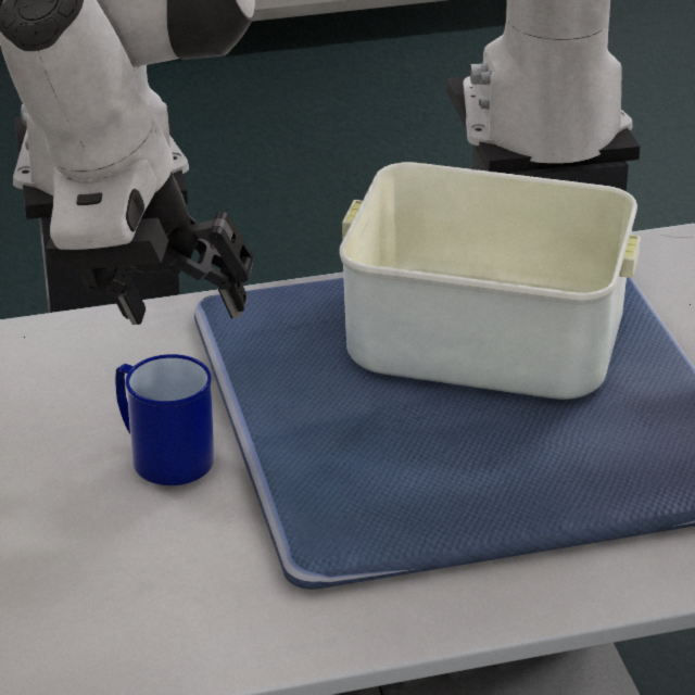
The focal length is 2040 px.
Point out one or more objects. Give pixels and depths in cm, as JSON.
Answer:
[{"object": "white box", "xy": [515, 294], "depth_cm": 176.7}, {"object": "blue cup", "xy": [149, 416], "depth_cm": 171.6}]

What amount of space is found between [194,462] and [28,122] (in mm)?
548

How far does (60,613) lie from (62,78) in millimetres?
426

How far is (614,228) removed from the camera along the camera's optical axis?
1.922 m

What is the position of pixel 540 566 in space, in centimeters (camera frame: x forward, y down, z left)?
(166.8, 17.9, -15.8)

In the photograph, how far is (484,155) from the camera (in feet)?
7.306

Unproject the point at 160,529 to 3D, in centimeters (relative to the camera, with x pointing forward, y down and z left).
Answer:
(170.9, 15.3, 15.7)

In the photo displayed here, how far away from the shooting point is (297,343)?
1902 mm

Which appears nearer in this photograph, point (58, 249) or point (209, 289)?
point (58, 249)

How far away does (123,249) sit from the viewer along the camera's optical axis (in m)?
1.580

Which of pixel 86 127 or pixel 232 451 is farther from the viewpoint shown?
pixel 232 451

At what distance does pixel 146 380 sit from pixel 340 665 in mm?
336

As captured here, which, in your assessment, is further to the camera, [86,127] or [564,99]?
[564,99]

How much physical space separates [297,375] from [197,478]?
15.7 cm

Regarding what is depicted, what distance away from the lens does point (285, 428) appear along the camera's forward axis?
1.790 meters

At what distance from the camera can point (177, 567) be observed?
5.474 ft

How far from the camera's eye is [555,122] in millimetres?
2197

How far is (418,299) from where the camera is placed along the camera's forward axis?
179.7 centimetres
